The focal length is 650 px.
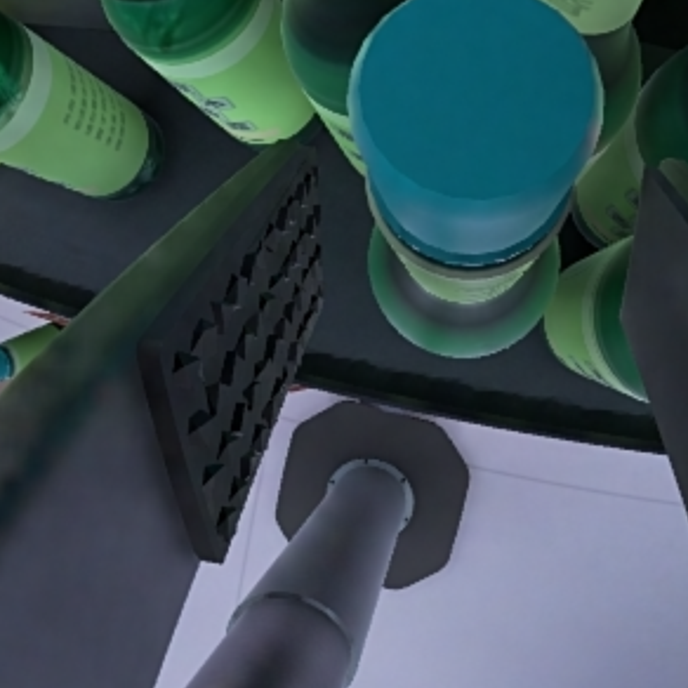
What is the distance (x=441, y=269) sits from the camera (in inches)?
2.44

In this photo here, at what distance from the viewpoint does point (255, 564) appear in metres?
1.644

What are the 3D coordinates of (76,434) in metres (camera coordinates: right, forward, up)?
(-0.017, 0.038, -0.006)

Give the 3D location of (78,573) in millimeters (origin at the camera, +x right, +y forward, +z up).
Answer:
(-17, 38, -15)

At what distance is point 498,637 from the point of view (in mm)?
1541

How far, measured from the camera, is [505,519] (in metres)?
1.525

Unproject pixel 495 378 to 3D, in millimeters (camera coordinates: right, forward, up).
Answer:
(66, 276, -16)

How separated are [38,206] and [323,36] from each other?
239 millimetres

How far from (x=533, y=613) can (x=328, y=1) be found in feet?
5.468

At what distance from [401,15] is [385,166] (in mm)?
10

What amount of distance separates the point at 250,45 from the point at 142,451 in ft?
0.557

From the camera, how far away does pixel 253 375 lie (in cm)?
6.7

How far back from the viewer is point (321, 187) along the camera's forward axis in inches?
11.30

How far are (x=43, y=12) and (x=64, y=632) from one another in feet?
1.187

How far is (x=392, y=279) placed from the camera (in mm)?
138

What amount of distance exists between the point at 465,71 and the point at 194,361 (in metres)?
0.029

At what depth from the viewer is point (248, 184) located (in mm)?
70

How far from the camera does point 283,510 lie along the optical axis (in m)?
1.594
